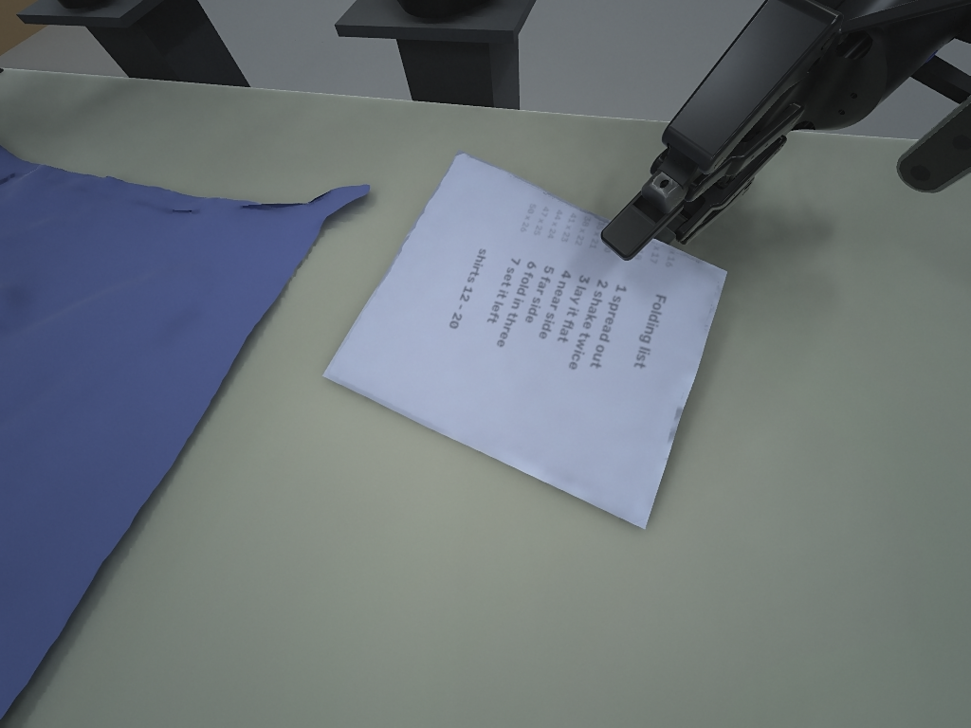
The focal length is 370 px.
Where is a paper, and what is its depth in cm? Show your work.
Position in the image: (573, 363)
Edge pixels: (391, 262), (686, 400)
Span in pixels = √((686 - 391)² + (400 - 262)²) = 326 px
Real span ≈ 20.6 cm
Distance = focal length × real span / span in pixels = 370 × 20.6 / 326 = 23.4 cm
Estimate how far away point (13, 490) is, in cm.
24.1
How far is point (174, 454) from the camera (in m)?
0.24
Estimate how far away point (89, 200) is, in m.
0.37
